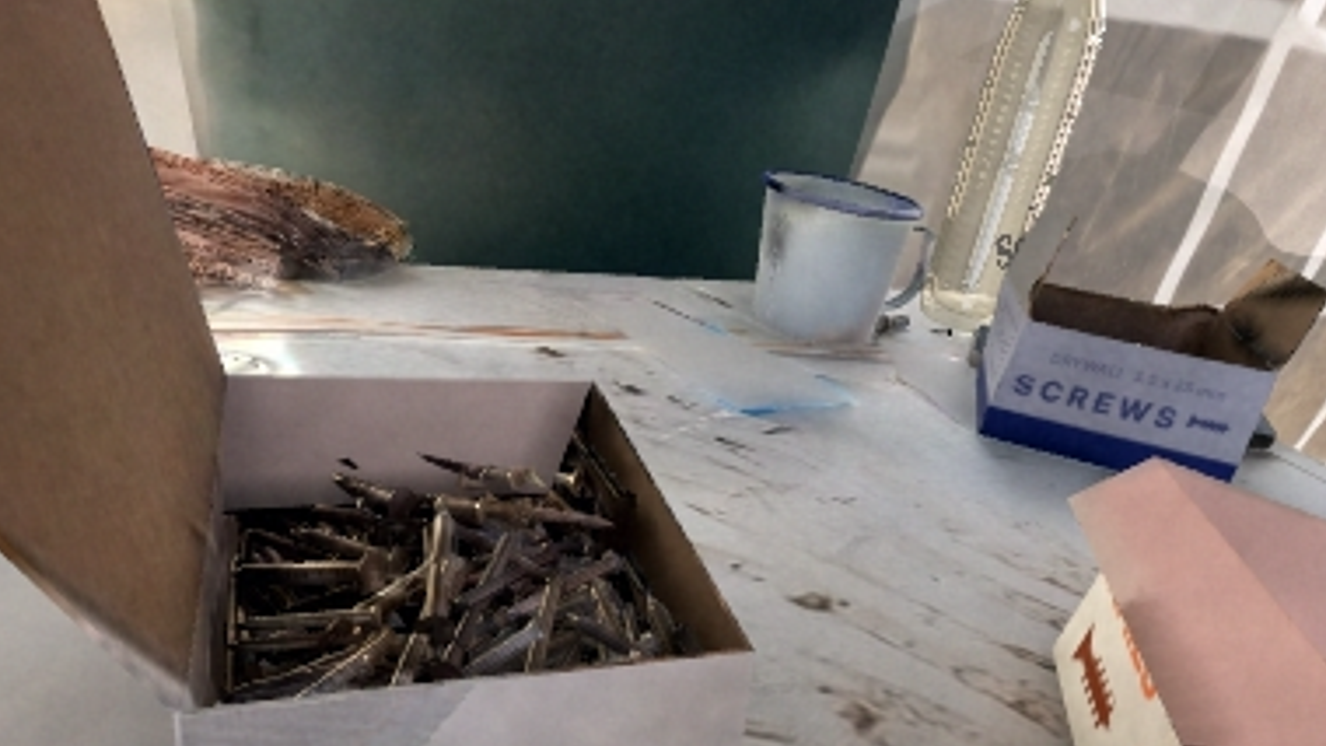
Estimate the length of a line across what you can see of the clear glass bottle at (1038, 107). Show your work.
Actual size ≈ 5.9 cm
Edges: (979, 87), (1077, 121)
Apparent size = √((1077 - 979)² + (121 - 87)²) = 104 px
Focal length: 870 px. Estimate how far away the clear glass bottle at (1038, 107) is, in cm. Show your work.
Depth = focal length × actual size / apparent size = 870 × 5.9 / 104 = 49.4 cm
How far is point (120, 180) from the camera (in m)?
0.144
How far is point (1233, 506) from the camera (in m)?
0.202
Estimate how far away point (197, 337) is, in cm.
17.2
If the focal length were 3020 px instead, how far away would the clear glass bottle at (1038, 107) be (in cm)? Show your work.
Depth = focal length × actual size / apparent size = 3020 × 5.9 / 104 = 171.3 cm
